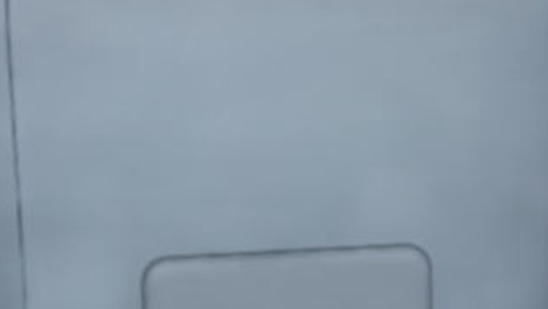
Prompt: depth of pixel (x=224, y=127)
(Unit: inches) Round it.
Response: 4

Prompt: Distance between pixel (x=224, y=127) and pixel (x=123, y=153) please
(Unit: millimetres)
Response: 8

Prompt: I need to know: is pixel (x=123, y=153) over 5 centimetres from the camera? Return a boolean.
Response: true

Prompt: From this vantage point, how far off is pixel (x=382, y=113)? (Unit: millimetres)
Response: 111

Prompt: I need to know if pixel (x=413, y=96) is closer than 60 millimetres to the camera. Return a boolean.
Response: false

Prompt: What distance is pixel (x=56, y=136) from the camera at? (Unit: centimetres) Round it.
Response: 11

